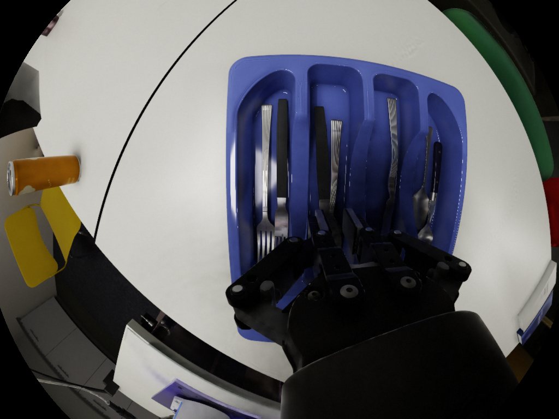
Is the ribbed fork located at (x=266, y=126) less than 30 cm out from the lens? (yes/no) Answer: yes
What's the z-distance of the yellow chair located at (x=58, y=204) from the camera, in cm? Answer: 63.7
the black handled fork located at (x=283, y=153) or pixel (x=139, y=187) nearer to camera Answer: black handled fork located at (x=283, y=153)
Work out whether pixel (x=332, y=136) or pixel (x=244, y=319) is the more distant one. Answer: pixel (x=332, y=136)
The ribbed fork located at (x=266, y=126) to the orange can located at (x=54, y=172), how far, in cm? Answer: 37.5
